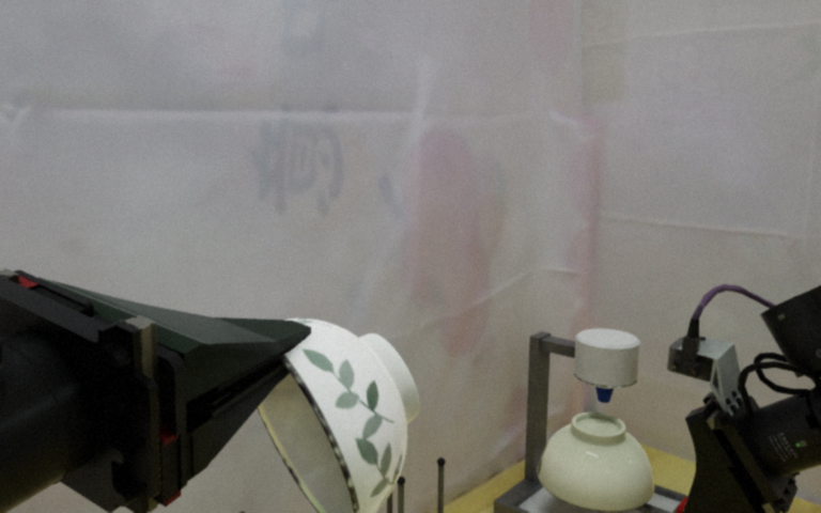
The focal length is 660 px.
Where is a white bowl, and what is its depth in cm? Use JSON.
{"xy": [610, 475], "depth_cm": 61.8}
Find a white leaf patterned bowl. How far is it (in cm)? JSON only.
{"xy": [338, 392], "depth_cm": 29.1}
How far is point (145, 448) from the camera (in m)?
0.236
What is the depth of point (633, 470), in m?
0.624
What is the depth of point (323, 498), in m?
0.360
